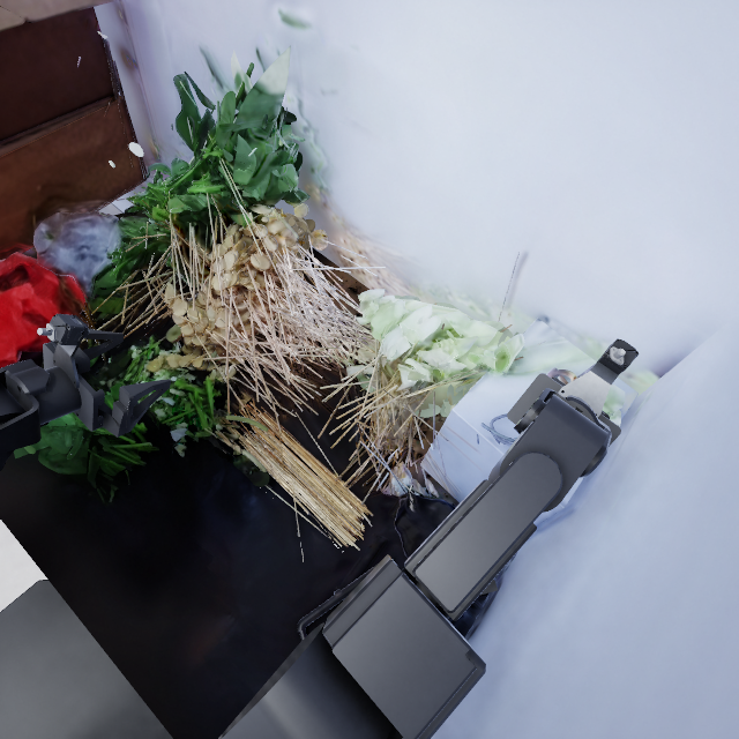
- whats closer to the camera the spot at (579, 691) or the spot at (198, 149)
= spot at (579, 691)
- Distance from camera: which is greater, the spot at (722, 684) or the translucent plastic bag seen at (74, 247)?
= translucent plastic bag seen at (74, 247)
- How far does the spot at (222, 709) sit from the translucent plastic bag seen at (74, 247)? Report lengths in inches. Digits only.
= 33.9
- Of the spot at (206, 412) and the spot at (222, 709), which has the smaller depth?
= spot at (222, 709)
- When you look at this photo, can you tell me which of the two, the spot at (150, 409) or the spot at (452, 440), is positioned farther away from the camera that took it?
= spot at (150, 409)
